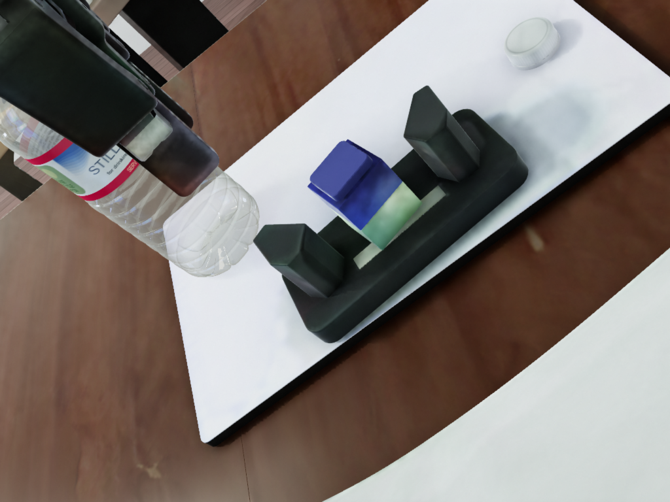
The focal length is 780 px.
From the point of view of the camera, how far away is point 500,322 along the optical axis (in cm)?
35.5

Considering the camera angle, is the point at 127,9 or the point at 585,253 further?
the point at 127,9

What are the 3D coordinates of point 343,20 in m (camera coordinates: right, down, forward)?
(0.007, -0.171, 0.574)

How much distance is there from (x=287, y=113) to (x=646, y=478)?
17.05 inches

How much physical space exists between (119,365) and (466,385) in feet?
0.864

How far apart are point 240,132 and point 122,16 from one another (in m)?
0.635

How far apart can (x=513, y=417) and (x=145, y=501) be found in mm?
261

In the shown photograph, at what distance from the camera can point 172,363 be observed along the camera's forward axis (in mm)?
484

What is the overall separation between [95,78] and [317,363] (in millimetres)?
211

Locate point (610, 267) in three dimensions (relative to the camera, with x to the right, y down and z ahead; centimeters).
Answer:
(11.9, 0.7, 33.6)

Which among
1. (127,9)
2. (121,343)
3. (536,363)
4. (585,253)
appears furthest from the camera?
(127,9)

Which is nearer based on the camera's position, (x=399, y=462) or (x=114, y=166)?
(x=399, y=462)

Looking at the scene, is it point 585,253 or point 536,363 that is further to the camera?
point 585,253

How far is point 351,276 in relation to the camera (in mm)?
396

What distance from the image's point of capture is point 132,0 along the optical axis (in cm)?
107.7

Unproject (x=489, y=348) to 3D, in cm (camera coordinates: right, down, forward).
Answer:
(7.0, 4.4, 35.1)

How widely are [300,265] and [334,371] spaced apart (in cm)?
6.1

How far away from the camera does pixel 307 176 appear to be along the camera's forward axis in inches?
19.18

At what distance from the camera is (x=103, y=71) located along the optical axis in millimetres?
232

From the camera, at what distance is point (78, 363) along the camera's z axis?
0.548m

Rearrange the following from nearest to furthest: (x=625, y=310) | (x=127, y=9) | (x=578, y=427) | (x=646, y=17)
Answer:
(x=578, y=427), (x=625, y=310), (x=646, y=17), (x=127, y=9)

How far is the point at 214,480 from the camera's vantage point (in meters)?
0.410

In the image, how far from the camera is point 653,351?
211 mm
